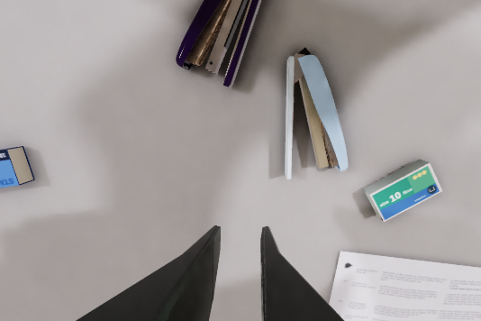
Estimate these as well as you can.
aligned with the light blue stapler at (x=302, y=64) within 5 cm? Write 1 for yes and 0 for no.
Answer: 0
Left or right: where is the blue staple box at (x=5, y=168) relative to the jaws?
Answer: Left
Approach-axis distance from fingertips to the blue staple box at (x=5, y=168), please. (in cm)
Answer: ~7.3 cm
how far left right up down to get on the green blue staple box at (x=403, y=194)
(in cm)
Answer: 12.0 cm to the right / 0.9 cm up
Give the horizontal offset in the image from the fingertips to point (x=227, y=113). (in cm)
Answer: 2.1 cm to the left
Can you tell how far the light blue stapler at (x=302, y=64) is from the camera? (in cm)
Answer: ~16.8 cm
How far in front of the tool tip does the green blue staple box at (x=403, y=194) sit along the approach axis, ignoring sideways offset? (in cm)
Answer: ~8.4 cm
